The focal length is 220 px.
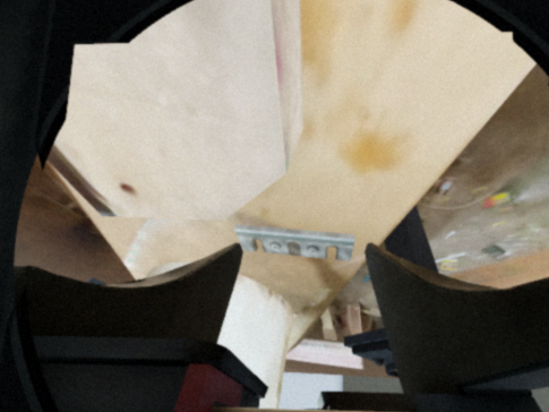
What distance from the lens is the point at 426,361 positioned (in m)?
0.073

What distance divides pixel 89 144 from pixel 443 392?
14.7 cm

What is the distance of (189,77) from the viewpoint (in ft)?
0.194

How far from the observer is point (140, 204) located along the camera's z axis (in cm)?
10.6

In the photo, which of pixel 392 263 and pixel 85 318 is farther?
pixel 392 263

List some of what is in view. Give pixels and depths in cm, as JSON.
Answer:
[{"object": "grey slotted metal blade", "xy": [285, 239], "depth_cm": 15.5}]

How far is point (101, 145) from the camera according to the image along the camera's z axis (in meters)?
0.085

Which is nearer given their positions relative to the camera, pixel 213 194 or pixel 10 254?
pixel 10 254

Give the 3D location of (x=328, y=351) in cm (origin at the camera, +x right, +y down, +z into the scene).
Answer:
(12.3, 30.1, 44.1)

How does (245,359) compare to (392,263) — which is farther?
(245,359)

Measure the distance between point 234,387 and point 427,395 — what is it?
0.058 meters

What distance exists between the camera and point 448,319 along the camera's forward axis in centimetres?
5.9

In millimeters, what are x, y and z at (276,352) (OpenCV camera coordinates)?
(8, 139, 210)

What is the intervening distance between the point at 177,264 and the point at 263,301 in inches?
3.65

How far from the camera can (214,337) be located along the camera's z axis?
12.1 cm

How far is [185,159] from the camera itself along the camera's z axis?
0.080 m

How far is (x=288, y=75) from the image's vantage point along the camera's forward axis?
0.203 ft
